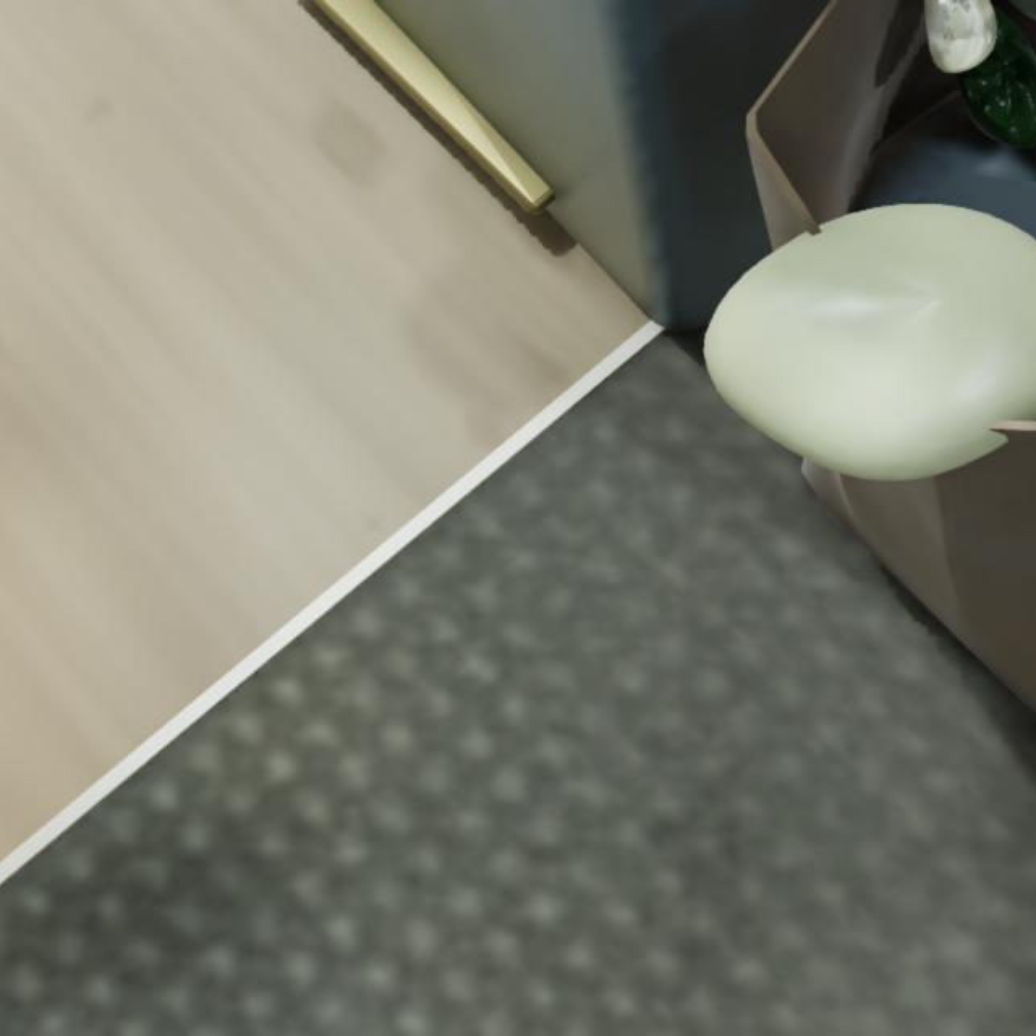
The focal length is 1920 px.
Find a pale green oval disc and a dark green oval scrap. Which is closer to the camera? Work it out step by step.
Pale green oval disc: pixel (865, 327), depth ≈ 53.8 cm
Dark green oval scrap: pixel (1017, 89), depth ≈ 65.0 cm
Comparison: 53.8 < 65.0
Closer: pale green oval disc
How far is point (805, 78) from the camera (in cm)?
59.8
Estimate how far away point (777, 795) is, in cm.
89.1
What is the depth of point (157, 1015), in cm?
88.7
